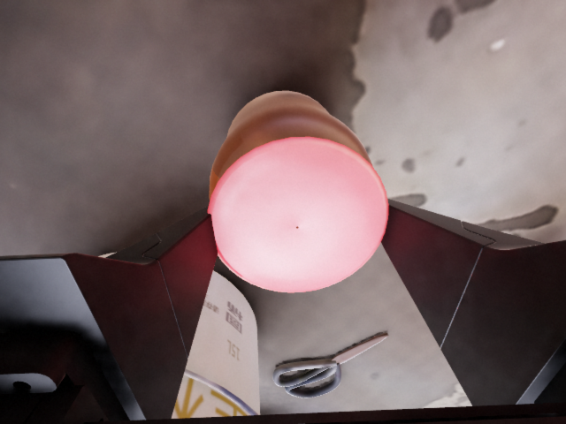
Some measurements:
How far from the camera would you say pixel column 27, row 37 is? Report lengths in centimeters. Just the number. 16.9
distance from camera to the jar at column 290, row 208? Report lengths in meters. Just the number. 0.094
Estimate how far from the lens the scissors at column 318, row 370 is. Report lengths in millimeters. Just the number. 357
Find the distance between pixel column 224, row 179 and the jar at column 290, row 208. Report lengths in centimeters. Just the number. 2.6
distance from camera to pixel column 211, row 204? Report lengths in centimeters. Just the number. 9.1
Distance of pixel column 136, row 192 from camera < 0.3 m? Yes
